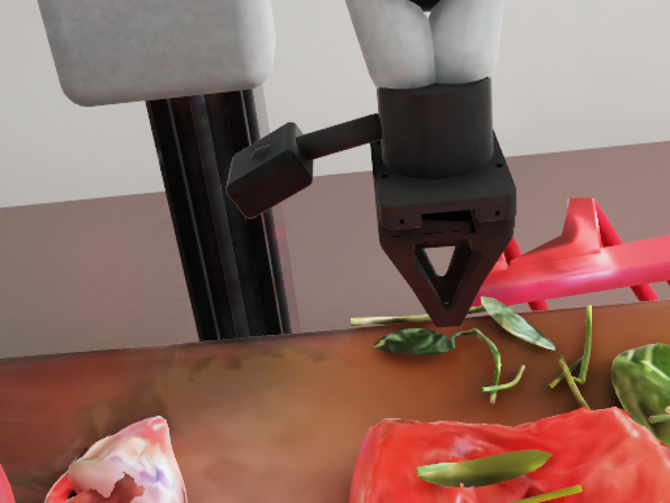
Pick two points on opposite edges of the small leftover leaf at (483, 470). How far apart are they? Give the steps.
Real size ≈ 6.1 cm
Endpoints: (424, 480), (547, 461)
Size in pixels = sqrt((547 - 424)^2 + (480 - 461)^2) = 124 px
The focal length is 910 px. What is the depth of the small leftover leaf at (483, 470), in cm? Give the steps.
Depth = focal length * real size / size in pixels = 910 * 6.1 / 124 = 44.8 cm
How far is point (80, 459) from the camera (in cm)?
52.6
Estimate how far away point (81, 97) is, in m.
0.705
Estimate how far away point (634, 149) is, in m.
2.234
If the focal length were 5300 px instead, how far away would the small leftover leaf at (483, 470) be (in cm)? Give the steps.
Depth = focal length * real size / size in pixels = 5300 * 6.1 / 124 = 260.7 cm
